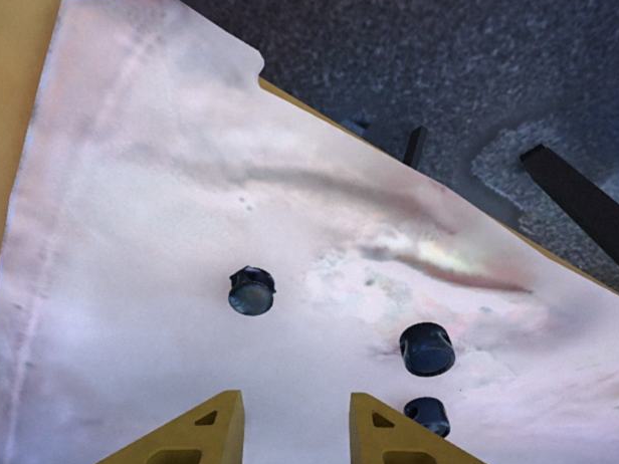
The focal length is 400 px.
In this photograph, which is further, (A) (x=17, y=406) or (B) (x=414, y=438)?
(A) (x=17, y=406)

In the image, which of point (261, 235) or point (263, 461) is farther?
point (263, 461)

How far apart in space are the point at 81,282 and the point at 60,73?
0.06 meters

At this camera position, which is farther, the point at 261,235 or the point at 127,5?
the point at 261,235

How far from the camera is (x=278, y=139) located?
0.314 feet

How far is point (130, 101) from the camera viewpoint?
9.0cm

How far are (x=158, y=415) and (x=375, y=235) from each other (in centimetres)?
12.0

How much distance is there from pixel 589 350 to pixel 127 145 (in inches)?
6.39

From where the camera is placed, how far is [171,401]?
15.8 cm

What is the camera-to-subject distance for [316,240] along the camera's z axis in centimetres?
11.4

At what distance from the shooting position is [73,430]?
169mm

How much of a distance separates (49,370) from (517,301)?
0.16 m

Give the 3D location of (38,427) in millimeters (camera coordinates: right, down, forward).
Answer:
(-113, 82, 168)

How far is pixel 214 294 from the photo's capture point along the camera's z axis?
0.411ft

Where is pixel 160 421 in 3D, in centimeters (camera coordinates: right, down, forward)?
(-6.2, 7.8, 16.5)

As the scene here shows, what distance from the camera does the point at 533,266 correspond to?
119mm

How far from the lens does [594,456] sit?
0.612ft
